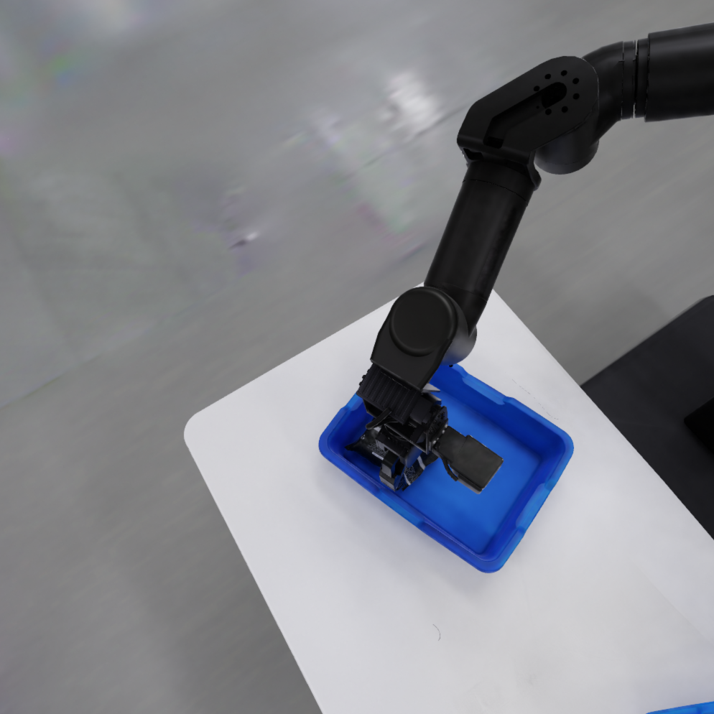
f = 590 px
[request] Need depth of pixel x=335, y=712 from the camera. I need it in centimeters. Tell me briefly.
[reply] Pixel x=335, y=712 lies at roughly 82 centimeters from the camera.
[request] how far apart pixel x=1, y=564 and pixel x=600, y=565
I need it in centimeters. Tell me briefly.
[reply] The real-world distance between pixel x=1, y=564 and pixel x=600, y=565 is approximately 162 centimeters.
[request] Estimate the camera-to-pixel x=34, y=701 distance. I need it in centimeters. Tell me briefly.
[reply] Seen from the camera, pixel x=34, y=701 lies at a depth of 154 centimeters.
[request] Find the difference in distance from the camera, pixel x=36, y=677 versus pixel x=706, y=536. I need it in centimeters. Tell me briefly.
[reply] Pixel x=36, y=677 sits deeper in the scene than pixel x=706, y=536, by 69 centimeters.
